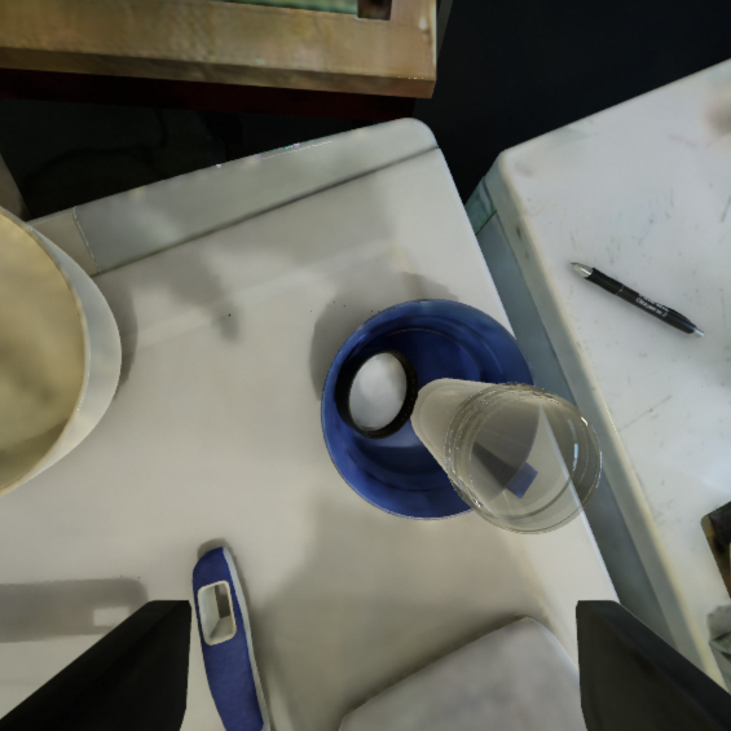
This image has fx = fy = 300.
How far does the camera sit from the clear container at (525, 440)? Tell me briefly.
Around 5.3 inches.
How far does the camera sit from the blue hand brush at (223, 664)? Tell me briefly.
Around 6.5 inches.
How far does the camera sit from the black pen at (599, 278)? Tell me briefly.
Around 10.8 inches.
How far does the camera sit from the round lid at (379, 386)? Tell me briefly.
Around 6.8 inches.
